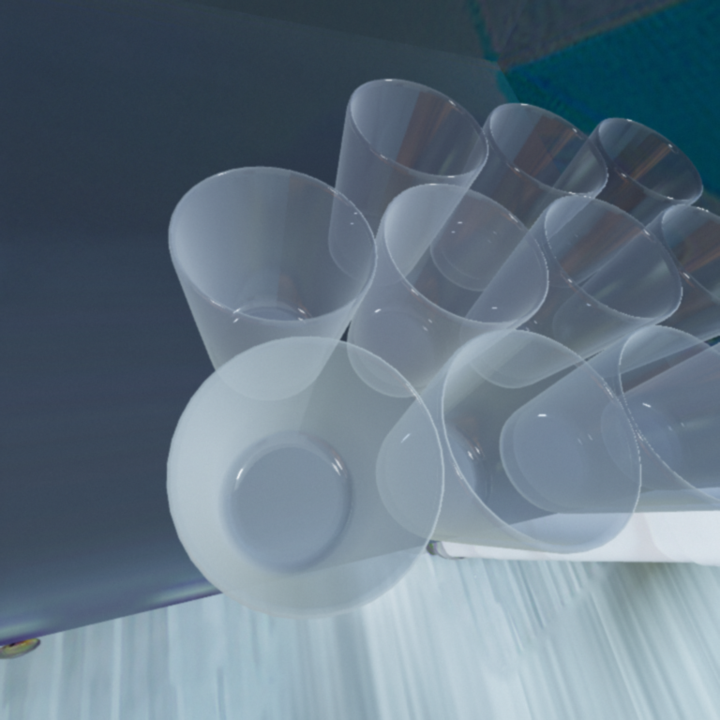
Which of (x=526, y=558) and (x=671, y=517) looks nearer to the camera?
(x=671, y=517)

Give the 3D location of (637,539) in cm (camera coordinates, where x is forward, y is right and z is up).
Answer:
(22.8, 16.4, -10.6)

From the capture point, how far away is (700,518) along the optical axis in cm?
19.5

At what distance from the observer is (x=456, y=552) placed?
44.0 centimetres

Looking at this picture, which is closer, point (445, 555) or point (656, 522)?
point (656, 522)

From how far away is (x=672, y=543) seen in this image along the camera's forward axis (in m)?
0.210

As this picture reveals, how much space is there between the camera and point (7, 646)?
0.304 metres

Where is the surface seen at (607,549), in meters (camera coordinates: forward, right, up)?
(0.249, 0.160, -0.123)

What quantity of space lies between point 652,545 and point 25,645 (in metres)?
0.461

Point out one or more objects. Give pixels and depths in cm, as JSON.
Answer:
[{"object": "clear cup", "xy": [564, 423], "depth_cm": 10.9}]

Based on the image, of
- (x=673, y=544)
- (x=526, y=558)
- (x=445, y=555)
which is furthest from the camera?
(x=445, y=555)

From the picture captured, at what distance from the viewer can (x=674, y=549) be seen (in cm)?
21.1

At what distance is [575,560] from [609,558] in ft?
0.112

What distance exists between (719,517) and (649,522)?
3.9 centimetres

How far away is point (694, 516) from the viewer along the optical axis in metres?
0.197

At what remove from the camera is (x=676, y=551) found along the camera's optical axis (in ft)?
0.689

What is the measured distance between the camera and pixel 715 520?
18.9cm

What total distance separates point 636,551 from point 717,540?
0.051 metres
